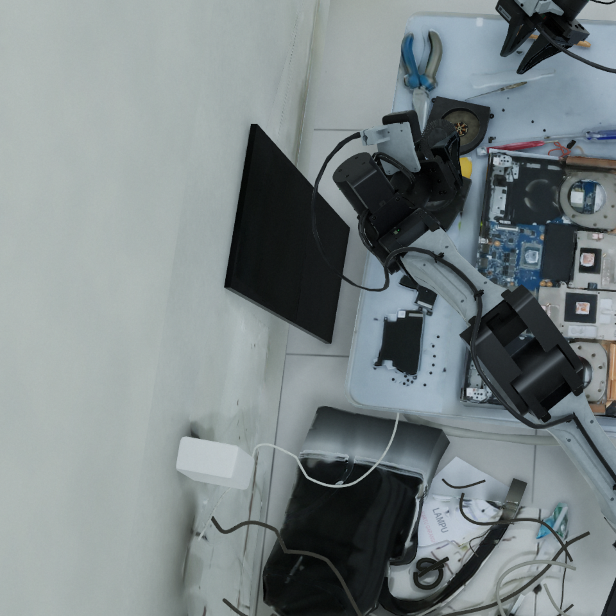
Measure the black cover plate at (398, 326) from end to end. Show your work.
Real span ≈ 8.7 cm
Opposite edges: (394, 368), (409, 310)
Span in the image = √((409 - 394)² + (368 - 310)²) = 60 px
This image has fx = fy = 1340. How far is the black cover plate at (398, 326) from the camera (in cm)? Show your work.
Depth = focal length · real span / span in the image = 1340 · 8.7 / 60 = 194.3 cm
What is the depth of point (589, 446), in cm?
153.8
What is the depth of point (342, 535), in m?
2.014
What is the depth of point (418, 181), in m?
1.750
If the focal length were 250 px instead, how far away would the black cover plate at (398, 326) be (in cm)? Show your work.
Depth = focal length · real span / span in the image = 250 · 8.7 / 60 = 36.2 cm
